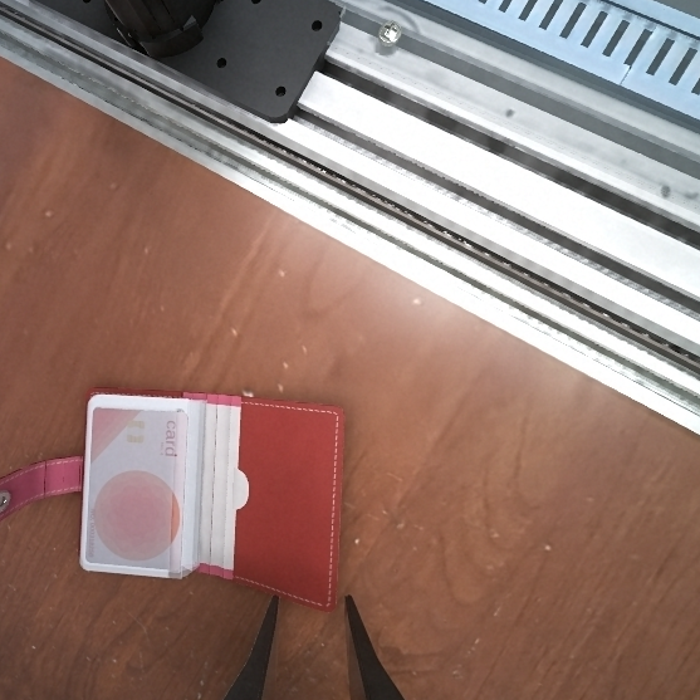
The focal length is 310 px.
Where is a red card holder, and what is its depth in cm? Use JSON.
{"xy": [236, 522], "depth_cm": 17.2}
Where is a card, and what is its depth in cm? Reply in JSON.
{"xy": [180, 458], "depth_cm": 16.7}
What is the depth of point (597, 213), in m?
0.155
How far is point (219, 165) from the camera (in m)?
0.202
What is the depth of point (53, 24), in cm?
20.2
